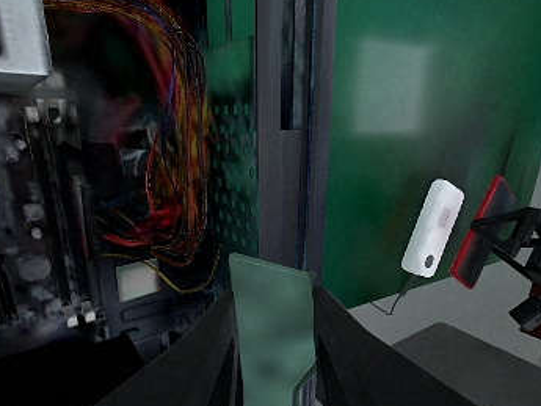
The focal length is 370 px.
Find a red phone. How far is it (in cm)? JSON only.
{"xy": [471, 268], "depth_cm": 56.2}
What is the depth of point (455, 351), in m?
0.542
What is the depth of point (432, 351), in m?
0.541
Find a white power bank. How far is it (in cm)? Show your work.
Position in the image: (441, 192)
Endpoints: (415, 274), (450, 183)
Size in the image = √((450 − 415)² + (274 − 183)²) = 97 px
True size ≈ 14.8 cm
Distance from the camera = focal length × true size ÷ size in the image = 370 × 14.8 ÷ 97 = 56.5 cm
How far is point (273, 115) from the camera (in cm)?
18.3
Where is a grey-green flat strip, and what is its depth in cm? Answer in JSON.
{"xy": [272, 339], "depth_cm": 12.0}
